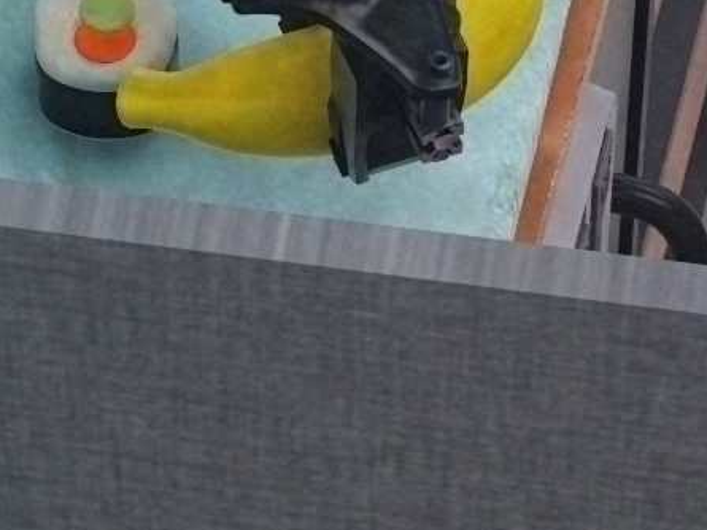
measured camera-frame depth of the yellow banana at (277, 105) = 1.33 metres.
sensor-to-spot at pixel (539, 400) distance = 1.18 metres.
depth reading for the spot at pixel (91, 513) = 1.24 metres.
